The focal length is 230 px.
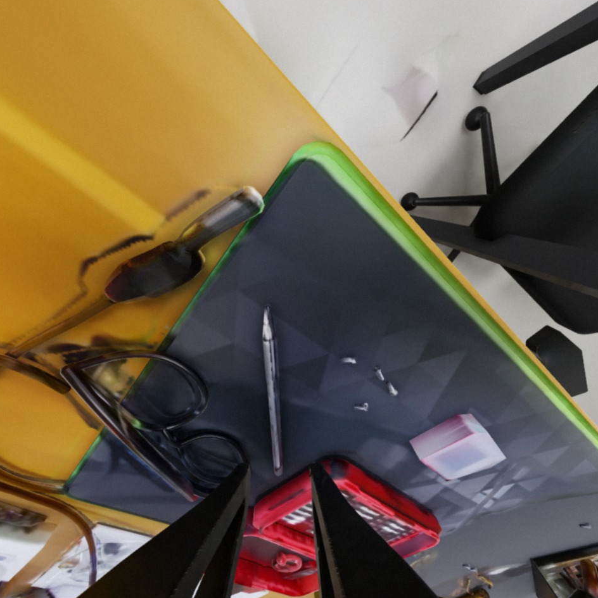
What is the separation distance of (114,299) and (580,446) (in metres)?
0.366

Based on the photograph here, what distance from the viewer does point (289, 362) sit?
0.464 ft

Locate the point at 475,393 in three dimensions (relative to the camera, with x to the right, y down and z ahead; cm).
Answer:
(12.4, 6.8, 16.3)

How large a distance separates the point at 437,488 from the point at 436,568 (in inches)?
8.38

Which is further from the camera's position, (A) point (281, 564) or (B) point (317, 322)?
(A) point (281, 564)

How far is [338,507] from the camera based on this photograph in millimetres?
69

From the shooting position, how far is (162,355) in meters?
0.128

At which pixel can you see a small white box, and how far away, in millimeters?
[462,451], 166 millimeters

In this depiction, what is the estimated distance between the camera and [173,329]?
126mm

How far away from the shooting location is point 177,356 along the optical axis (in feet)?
0.442

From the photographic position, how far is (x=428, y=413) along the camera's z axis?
16.9 cm

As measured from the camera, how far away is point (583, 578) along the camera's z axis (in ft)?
0.919

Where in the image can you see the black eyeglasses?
[116, 424]

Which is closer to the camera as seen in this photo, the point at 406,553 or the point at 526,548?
the point at 406,553

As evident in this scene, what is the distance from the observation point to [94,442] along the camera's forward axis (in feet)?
0.529

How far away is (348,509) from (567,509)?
37.2cm

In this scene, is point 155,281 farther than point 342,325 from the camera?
No

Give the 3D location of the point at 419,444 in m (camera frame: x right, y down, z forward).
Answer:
(0.092, 0.112, 0.175)

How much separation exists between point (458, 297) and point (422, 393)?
74 millimetres

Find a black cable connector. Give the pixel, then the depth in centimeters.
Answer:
(153, 274), 9.9 centimeters

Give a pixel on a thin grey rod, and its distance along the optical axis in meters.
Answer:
(274, 409), 0.151 meters
